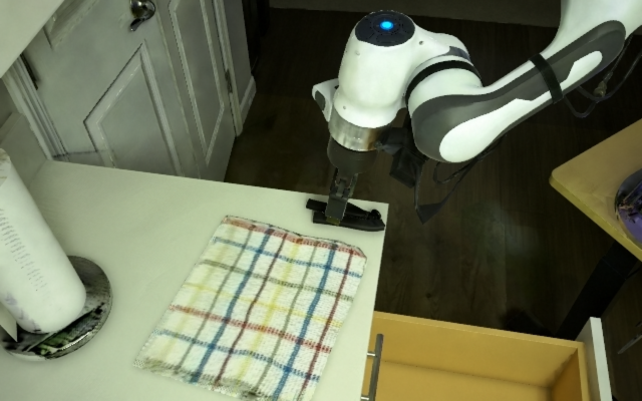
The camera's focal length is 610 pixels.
(1) Between the silver paper towel holder near [98, 283] and the pantry door near [180, 22], how far is it? (in m)
Solution: 0.969 metres.
(2) From the camera, how far is the silver paper towel holder near [98, 283]? (in m)
Solution: 0.930 metres.
(3) The point at [486, 360] — depth? (in m)
Solution: 1.247 metres.
(4) Which is at a greater distance from the camera, the point at [456, 202] or the pantry door near [180, 22]?
Solution: The point at [456, 202].
(5) what depth is the point at [321, 272] at
(in m)
Solution: 0.953 metres.
